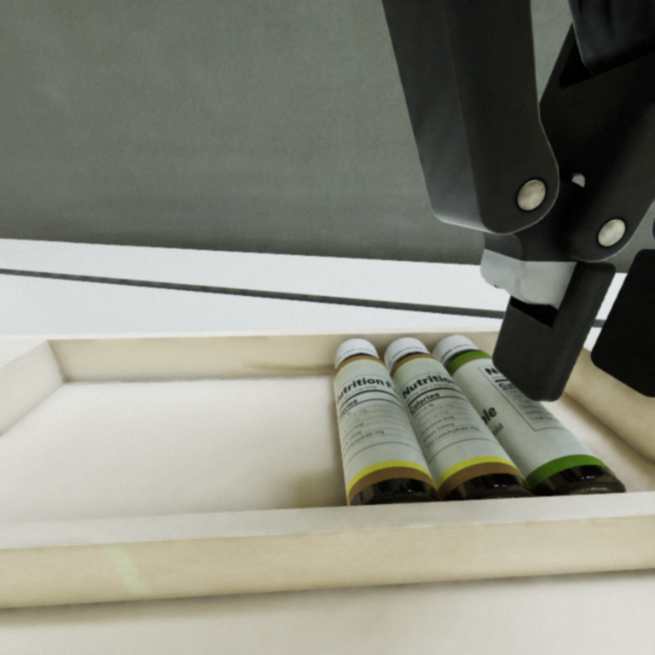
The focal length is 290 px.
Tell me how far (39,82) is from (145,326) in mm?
536

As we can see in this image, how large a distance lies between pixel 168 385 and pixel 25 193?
0.675 meters

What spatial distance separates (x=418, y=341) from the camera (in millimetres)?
135

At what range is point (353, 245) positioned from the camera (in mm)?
443

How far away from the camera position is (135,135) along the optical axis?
0.444 metres

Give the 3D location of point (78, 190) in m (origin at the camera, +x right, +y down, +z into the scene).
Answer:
(-0.431, -0.237, 0.506)

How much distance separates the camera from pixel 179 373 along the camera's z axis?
142 mm

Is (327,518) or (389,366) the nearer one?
(327,518)

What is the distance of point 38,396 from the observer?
0.126 meters

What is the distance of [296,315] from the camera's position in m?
0.222

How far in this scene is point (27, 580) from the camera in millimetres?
61

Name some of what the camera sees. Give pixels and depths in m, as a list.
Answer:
- white bottle [366, 449]: 0.079 m

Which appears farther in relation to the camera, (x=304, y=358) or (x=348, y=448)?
(x=304, y=358)

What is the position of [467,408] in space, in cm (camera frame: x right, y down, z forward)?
(4.4, 2.6, 9.2)

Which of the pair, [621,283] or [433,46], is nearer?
[433,46]

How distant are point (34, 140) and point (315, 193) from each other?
0.486m

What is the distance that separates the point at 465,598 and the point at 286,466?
0.058 m

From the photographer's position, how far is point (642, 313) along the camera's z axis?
0.083m
